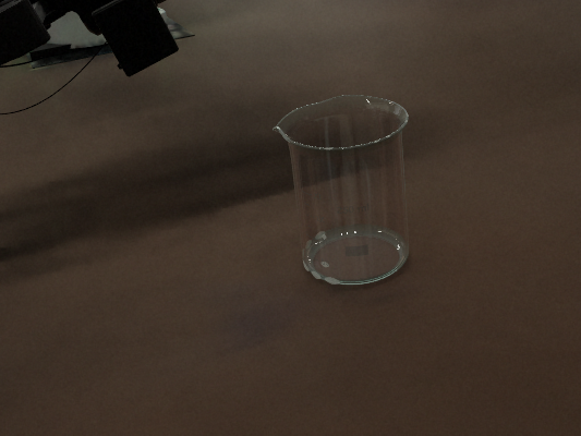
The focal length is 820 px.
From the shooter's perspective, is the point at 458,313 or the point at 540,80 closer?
the point at 458,313

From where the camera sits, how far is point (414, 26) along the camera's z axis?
95.5 cm

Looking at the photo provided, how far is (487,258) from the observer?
51.3 centimetres

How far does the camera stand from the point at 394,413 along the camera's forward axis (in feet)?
1.321

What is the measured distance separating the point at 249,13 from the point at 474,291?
27.78 inches

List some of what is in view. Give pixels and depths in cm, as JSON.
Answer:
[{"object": "glass beaker", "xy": [364, 142], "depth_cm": 52.3}]

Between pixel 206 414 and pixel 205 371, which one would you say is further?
pixel 205 371

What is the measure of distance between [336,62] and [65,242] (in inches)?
15.66

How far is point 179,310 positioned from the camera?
502 millimetres

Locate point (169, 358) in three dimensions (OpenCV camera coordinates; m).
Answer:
(-0.068, 0.079, 0.461)

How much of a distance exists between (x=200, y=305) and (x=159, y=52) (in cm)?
16.0

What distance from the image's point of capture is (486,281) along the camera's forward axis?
1.611ft

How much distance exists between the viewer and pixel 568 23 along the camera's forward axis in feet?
2.951

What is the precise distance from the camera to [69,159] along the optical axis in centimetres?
72.8

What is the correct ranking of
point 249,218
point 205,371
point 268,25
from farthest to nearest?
point 268,25, point 249,218, point 205,371

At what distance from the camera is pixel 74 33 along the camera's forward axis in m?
0.992

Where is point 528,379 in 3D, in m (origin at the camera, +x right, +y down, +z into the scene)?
(0.120, 0.082, 0.413)

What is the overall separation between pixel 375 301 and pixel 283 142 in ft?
0.836
